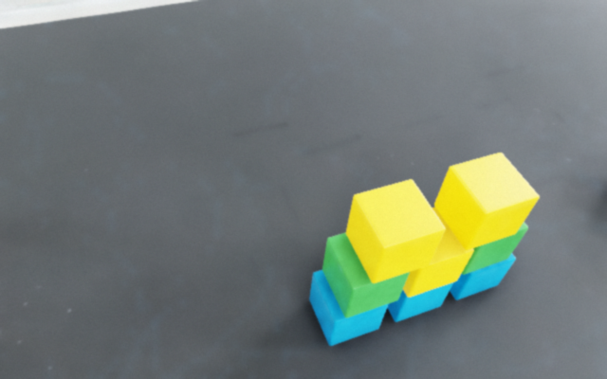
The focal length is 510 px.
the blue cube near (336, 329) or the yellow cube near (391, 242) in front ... the yellow cube
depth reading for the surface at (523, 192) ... 9.0 inches
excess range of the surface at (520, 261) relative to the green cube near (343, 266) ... 3.1 inches
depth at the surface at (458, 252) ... 9.6 inches
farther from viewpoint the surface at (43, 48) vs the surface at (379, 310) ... the surface at (43, 48)
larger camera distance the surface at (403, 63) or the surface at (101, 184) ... the surface at (403, 63)
